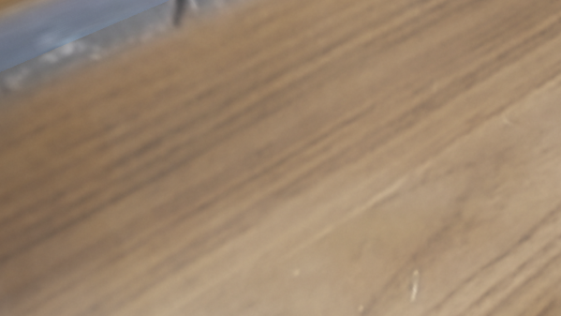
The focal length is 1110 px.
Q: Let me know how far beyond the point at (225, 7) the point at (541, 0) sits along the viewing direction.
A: Roughly 6.1 cm farther from the camera.
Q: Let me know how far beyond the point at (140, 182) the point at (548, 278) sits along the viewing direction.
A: Roughly 5.9 cm farther from the camera.
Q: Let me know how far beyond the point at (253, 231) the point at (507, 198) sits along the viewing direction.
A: Roughly 4.6 cm farther from the camera.
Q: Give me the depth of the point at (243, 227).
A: About 29.3 cm.
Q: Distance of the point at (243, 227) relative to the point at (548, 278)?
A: Around 10.7 cm, point to point.
